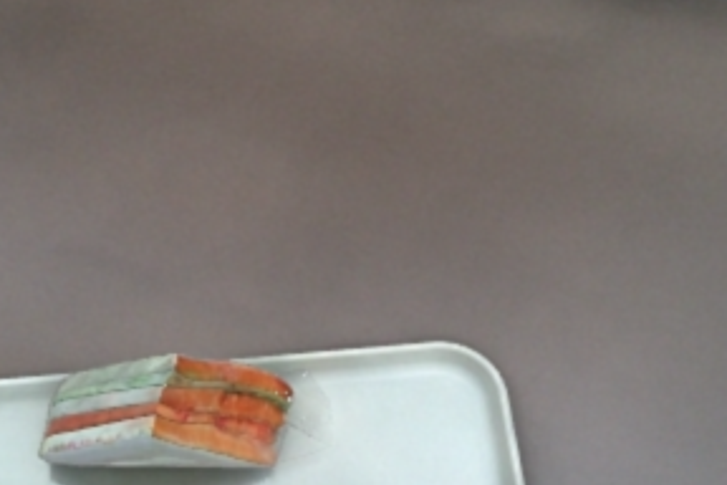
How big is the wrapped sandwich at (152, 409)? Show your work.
Physical span ≈ 15.9 cm
Edges: (47, 409), (333, 409)
Apparent span = 333 - 47 = 286 px
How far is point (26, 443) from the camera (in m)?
0.410
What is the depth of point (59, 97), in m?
0.592
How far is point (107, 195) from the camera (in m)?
0.519
